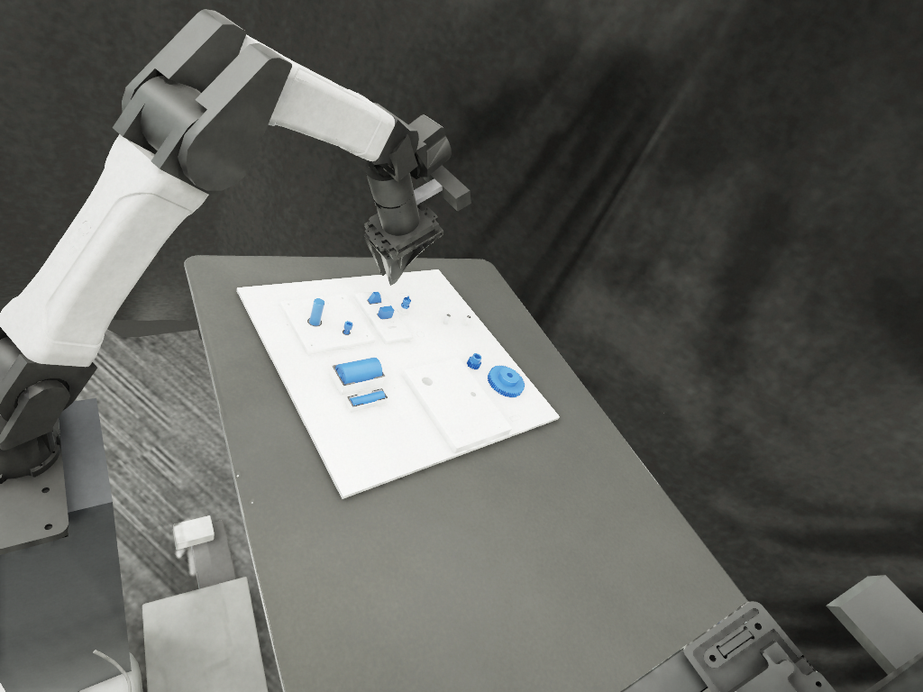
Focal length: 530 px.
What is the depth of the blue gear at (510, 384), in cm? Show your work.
Real size ≈ 6.1 cm
Edge pixels: (489, 372), (522, 391)
Size in pixels = sqrt((522 - 489)^2 + (391 - 372)^2) = 38 px
Distance from the camera = focal length * real size / size in pixels = 530 * 6.1 / 38 = 85.1 cm
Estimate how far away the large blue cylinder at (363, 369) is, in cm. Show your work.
Real size ≈ 6.1 cm
Edge pixels: (339, 375), (381, 366)
Size in pixels = sqrt((381 - 339)^2 + (375 - 366)^2) = 43 px
Distance from the camera = focal length * real size / size in pixels = 530 * 6.1 / 43 = 75.2 cm
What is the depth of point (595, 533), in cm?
72.4
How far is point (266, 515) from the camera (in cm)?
58.2
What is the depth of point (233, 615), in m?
1.115
